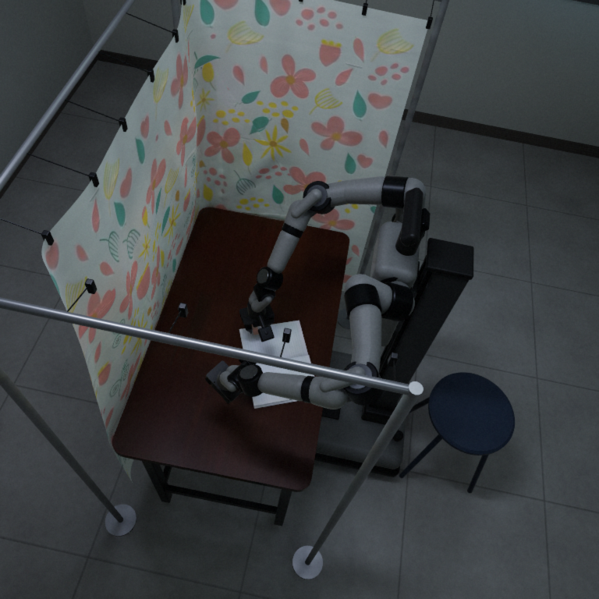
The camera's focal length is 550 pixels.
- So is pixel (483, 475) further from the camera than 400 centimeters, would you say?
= no
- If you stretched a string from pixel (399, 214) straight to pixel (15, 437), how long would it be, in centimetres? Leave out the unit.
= 188
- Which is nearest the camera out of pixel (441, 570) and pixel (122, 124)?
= pixel (122, 124)
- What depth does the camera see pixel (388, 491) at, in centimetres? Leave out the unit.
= 235
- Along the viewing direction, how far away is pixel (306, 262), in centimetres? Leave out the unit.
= 206
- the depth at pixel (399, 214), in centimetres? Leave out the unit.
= 156
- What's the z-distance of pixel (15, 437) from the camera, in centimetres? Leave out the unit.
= 234
